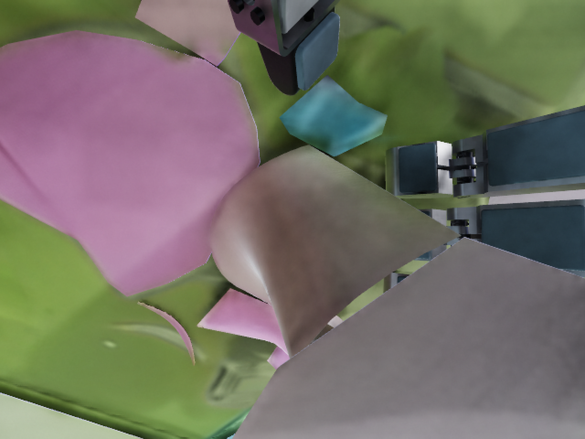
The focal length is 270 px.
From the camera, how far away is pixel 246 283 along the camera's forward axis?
0.508 feet

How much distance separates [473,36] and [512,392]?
152 mm

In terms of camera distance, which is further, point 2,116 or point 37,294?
point 37,294

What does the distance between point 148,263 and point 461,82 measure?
0.193 meters

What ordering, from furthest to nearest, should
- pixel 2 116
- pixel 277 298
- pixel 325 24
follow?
pixel 2 116, pixel 325 24, pixel 277 298

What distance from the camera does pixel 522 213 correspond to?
10.4cm

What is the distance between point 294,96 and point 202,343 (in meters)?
0.162

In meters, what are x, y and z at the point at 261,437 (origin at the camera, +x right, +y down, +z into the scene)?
(-0.005, 0.035, 0.043)

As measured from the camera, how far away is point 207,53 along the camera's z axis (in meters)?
0.119

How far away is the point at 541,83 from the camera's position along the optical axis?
147mm

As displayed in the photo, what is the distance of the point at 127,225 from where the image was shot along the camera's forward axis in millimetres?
143

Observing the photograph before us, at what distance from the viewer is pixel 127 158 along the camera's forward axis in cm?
13.1

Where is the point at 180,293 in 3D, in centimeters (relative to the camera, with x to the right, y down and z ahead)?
(-6.8, 4.4, 16.4)

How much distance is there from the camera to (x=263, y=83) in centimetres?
12.8

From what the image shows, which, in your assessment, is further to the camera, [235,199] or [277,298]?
[235,199]

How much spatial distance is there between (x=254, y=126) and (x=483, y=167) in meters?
0.105

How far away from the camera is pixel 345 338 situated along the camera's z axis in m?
0.039
